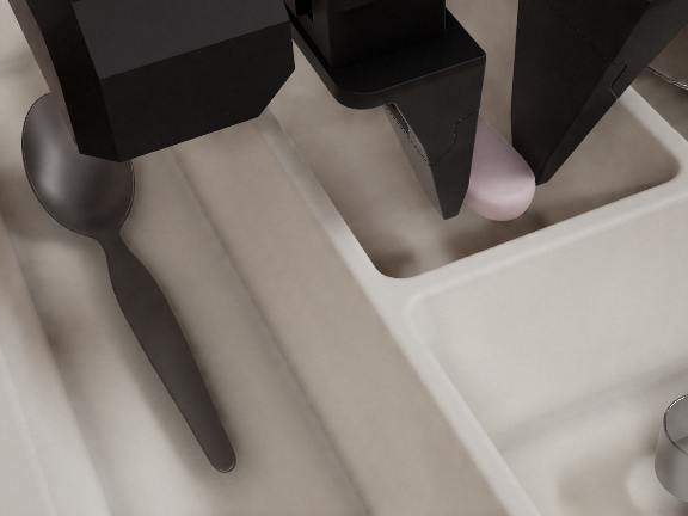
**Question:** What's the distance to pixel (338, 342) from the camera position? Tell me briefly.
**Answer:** Pixel (338, 342) sits about 29.0 centimeters away.

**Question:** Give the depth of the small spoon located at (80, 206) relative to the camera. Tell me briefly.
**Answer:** Around 36.2 centimeters.

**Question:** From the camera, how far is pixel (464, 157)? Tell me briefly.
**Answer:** It's roughly 27.9 centimeters from the lens.

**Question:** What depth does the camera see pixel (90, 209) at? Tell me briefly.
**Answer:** Around 36.2 centimeters.

